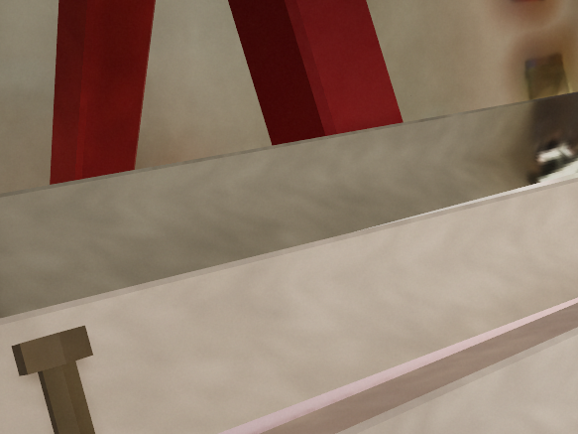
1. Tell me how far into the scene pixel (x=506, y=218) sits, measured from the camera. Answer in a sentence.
From where the picture was taken, pixel (x=506, y=218) is about 21.4cm away.
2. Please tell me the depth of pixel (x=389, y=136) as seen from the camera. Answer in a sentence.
From the viewpoint of this photo, pixel (x=389, y=136) is 27.5cm away.
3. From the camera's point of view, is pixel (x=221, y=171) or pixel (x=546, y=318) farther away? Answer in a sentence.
In this photo, of pixel (x=546, y=318) and pixel (x=221, y=171), the more distant one is pixel (x=221, y=171).
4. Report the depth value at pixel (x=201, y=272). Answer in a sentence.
The estimated depth of pixel (x=201, y=272) from the camera is 16.1cm.
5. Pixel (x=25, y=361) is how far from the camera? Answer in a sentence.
Looking through the camera, pixel (x=25, y=361) is about 11.8cm away.
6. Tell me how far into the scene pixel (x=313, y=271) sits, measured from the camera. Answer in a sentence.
The estimated depth of pixel (x=313, y=271) from the camera is 17.6cm.
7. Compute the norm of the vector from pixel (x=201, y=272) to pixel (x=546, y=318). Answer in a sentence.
The distance from pixel (x=201, y=272) to pixel (x=546, y=318) is 9.6cm.
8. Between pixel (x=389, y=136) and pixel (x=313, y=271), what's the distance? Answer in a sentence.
Measured in 3D, the distance from pixel (x=389, y=136) to pixel (x=313, y=271) is 11.1cm.
